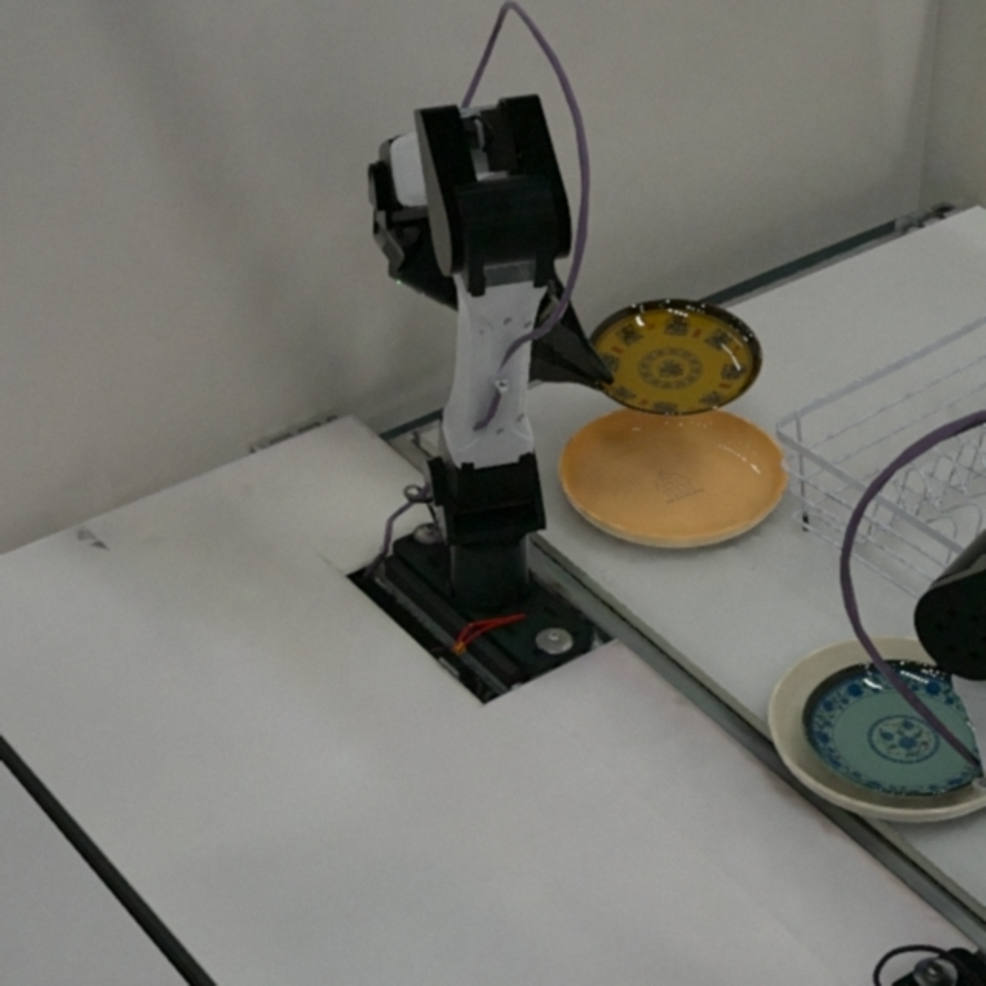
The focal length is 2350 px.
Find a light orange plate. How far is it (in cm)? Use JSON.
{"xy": [650, 462], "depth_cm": 207.2}
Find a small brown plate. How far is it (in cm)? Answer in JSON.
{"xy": [641, 348], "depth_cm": 202.1}
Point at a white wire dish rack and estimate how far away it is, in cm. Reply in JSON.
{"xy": [877, 375], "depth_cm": 198.8}
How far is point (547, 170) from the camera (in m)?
1.668
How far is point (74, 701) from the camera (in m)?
1.840
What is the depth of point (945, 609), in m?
1.315
